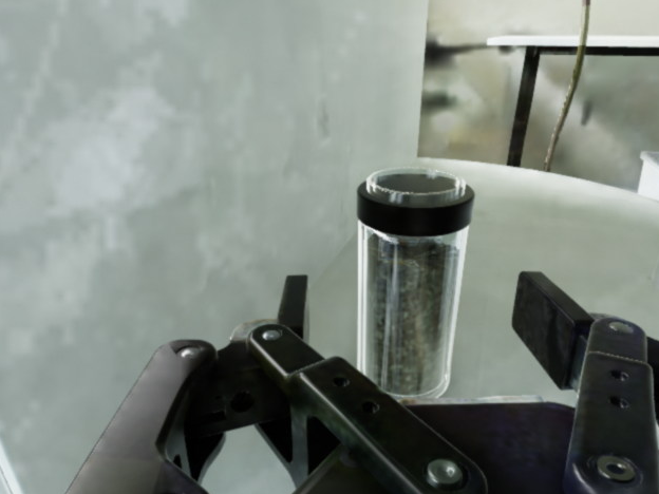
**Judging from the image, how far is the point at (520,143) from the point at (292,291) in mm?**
2020 mm

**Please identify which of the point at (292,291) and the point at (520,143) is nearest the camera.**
the point at (292,291)

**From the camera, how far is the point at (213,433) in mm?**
113 mm

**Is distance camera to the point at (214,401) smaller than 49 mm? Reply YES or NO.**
NO

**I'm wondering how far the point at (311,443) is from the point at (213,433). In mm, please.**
30 mm

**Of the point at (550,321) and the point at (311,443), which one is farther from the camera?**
the point at (550,321)

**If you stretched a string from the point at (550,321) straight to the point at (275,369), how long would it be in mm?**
84 mm

